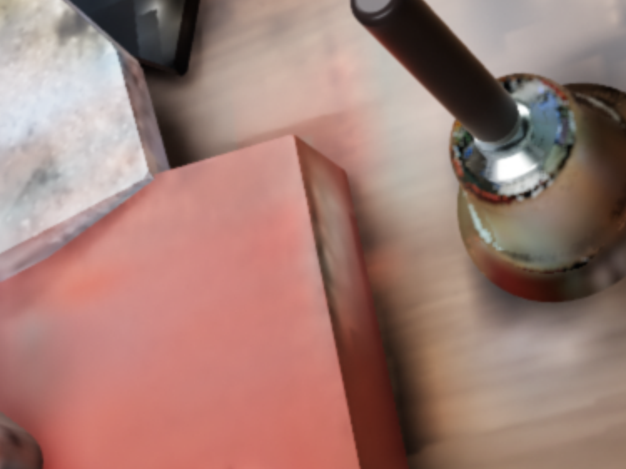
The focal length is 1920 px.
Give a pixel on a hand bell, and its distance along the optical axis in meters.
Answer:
[596, 187], 0.492 meters

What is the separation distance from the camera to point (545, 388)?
510 mm

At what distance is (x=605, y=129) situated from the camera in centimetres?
49.5

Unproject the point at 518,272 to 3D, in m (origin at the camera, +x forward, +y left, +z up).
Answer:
(0.516, -0.055, -0.010)

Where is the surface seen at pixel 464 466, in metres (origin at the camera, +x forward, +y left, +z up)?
(0.514, -0.041, -0.062)

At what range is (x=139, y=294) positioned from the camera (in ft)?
1.779

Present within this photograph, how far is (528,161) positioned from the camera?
48.1 cm

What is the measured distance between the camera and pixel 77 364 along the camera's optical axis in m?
0.545

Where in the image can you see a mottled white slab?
[25, 121]

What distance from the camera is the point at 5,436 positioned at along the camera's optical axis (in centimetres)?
52.8

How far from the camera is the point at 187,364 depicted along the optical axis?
1.729 ft

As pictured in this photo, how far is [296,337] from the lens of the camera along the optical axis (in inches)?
20.20
